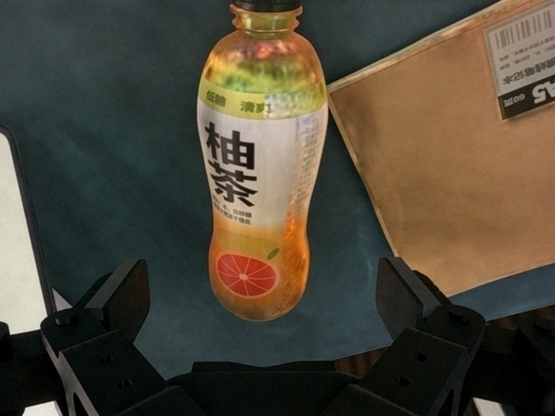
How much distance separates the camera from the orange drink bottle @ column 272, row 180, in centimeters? 19.1 cm
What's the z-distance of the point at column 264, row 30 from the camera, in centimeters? 16.6 cm
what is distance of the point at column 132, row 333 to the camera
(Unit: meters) 0.126 m
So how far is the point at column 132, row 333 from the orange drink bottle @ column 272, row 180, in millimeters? 96 mm
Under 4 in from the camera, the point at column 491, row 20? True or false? False
